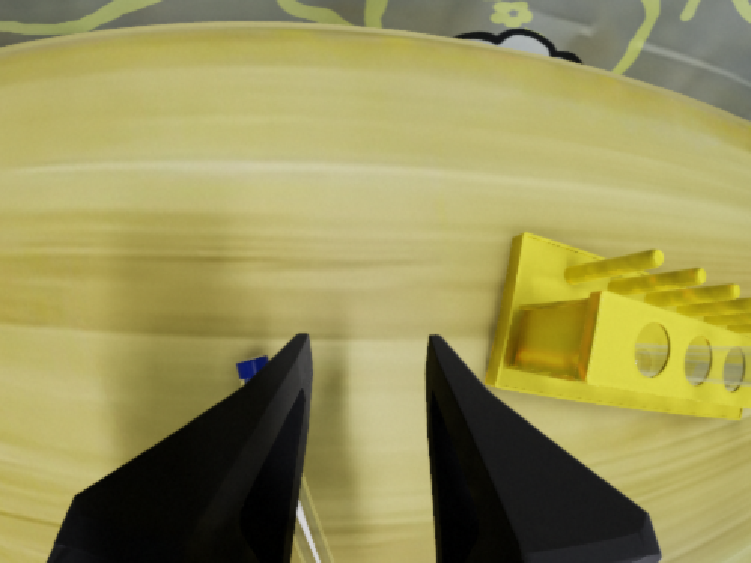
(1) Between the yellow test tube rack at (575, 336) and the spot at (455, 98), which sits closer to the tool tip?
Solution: the yellow test tube rack
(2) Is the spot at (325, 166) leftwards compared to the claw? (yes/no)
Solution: yes
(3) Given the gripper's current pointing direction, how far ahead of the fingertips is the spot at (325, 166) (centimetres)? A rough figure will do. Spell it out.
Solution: thirteen centimetres
